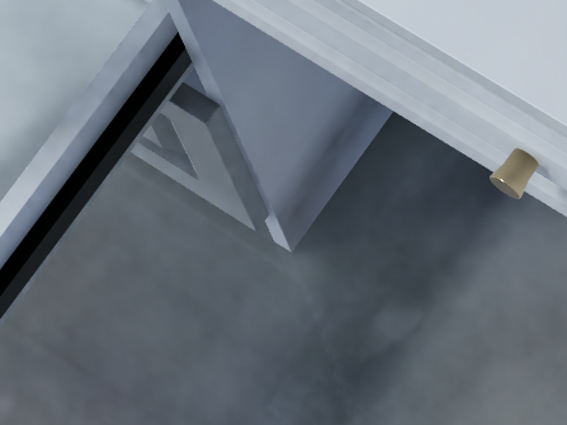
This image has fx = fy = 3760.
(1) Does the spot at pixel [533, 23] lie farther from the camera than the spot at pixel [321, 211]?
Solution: nope
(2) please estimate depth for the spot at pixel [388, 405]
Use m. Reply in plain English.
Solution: That's 2.73 m.
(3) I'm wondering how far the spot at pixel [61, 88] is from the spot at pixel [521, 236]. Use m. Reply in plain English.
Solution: About 0.43 m.
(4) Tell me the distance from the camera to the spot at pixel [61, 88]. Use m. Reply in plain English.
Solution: Somewhere near 2.49 m.
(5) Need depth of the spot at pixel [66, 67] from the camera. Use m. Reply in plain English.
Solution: It's roughly 2.50 m from the lens.
